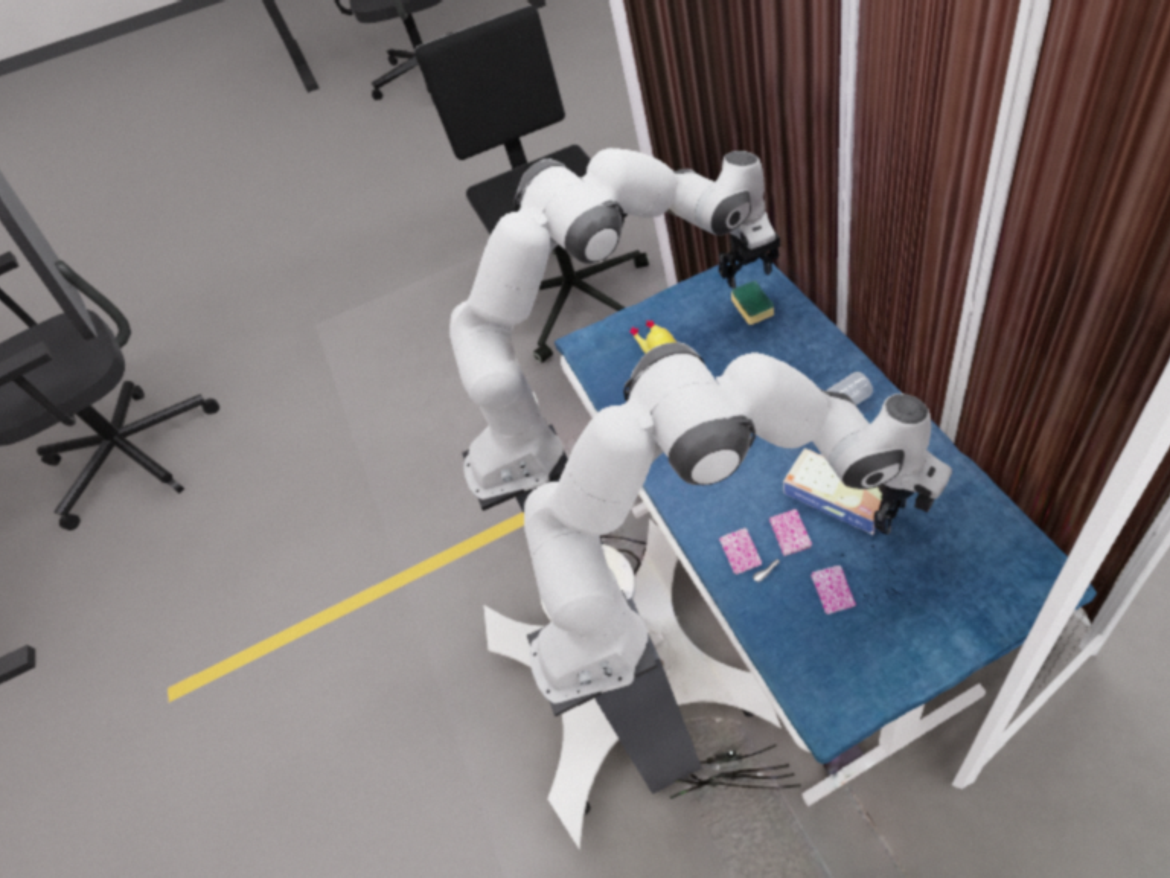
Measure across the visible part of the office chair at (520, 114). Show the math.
Physical size ~ 41.5 cm
Edge pixels: (449, 141), (561, 100)
Size in pixels = sqrt((561 - 449)**2 + (141 - 100)**2) = 119 px
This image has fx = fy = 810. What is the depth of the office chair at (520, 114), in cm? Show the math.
Depth = focal length * physical size / size in pixels = 810 * 41.5 / 119 = 282.5 cm
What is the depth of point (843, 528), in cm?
162.4
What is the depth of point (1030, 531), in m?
1.566
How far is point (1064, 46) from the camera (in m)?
1.227
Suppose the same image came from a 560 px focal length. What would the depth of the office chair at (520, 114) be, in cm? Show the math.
Depth = focal length * physical size / size in pixels = 560 * 41.5 / 119 = 195.3 cm
